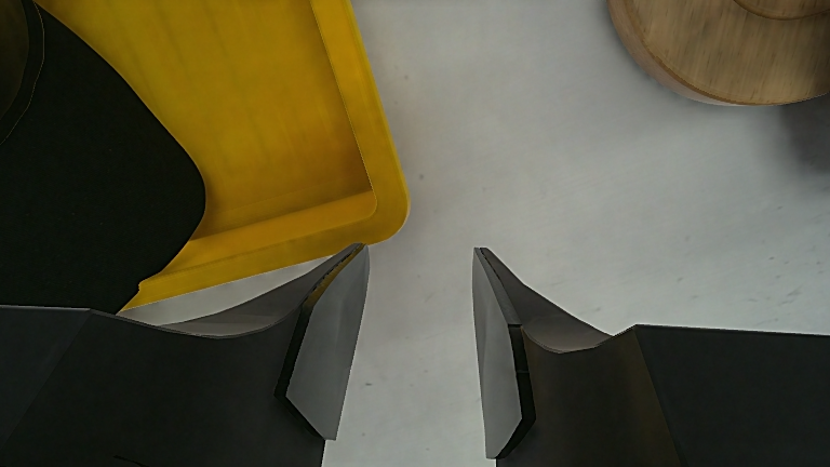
In this image, point x=90, y=234 sits on the gripper's left.
The gap from the gripper tips to point x=340, y=49 is around 7.9 cm.
Relative to the jaws, the side-to-side position of point x=450, y=248 is 1.7 cm right.
Ignoring sideways offset, point x=90, y=234 is ahead of the fingertips along the tool axis by 1.6 cm.
